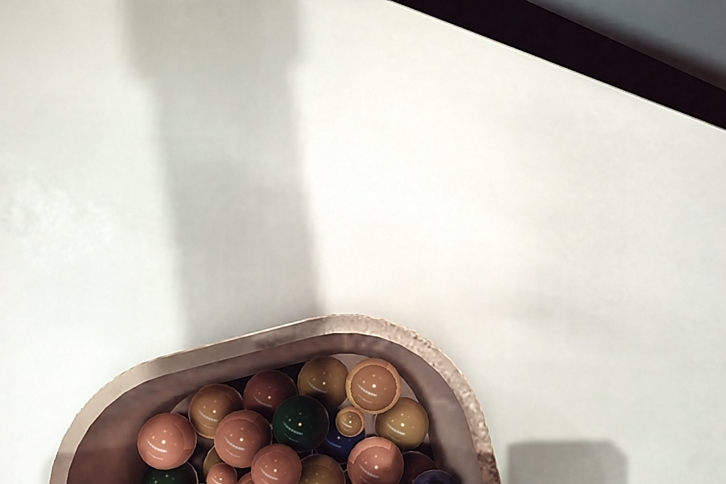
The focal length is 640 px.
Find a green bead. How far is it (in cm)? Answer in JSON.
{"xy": [306, 424], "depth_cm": 18.7}
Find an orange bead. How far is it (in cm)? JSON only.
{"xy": [363, 380], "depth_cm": 19.3}
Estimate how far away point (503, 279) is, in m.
0.22
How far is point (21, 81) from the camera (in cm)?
22.1
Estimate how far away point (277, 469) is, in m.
0.18
